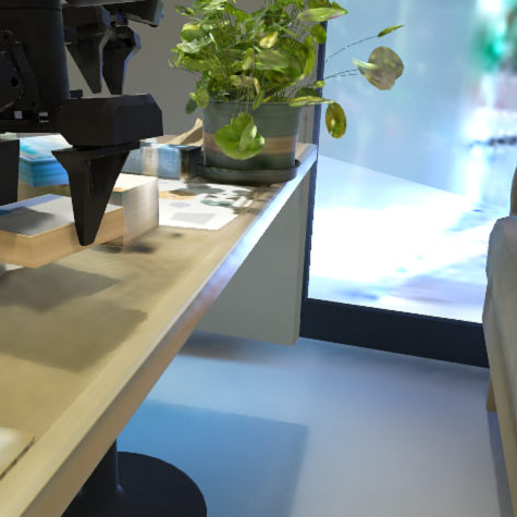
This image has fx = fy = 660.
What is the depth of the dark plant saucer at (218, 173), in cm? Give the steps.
Actual size ~ 13.5 cm
Edge pixels: (198, 168), (297, 173)
Size in pixels = sqrt((297 - 198)**2 + (173 - 168)**2) = 99 px
Distance = focal length * actual size / size in pixels = 660 * 13.5 / 99 = 90.0 cm
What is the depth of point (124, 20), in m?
0.873
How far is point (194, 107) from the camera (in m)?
0.917
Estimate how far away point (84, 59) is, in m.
0.813
